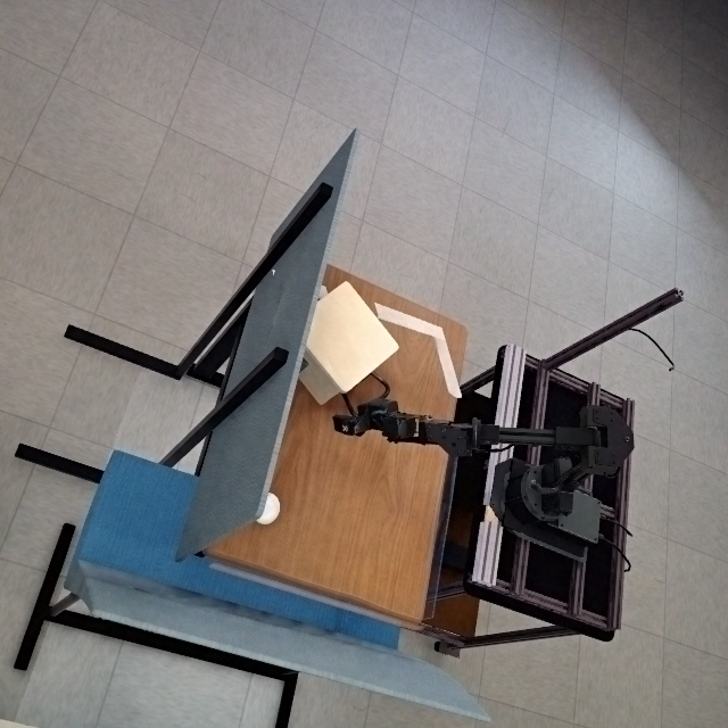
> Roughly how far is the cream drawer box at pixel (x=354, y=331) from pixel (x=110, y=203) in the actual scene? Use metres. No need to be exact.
1.0 meters.
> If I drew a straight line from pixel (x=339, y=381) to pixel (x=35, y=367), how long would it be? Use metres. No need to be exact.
0.9 meters.
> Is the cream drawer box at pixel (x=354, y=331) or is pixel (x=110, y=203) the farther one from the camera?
Pixel (x=110, y=203).
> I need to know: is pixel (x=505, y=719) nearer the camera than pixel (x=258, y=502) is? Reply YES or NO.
NO.
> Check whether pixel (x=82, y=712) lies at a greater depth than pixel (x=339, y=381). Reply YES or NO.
YES.
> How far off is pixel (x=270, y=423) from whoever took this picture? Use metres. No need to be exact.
1.2 meters.
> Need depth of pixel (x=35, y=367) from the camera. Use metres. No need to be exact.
2.0 meters.
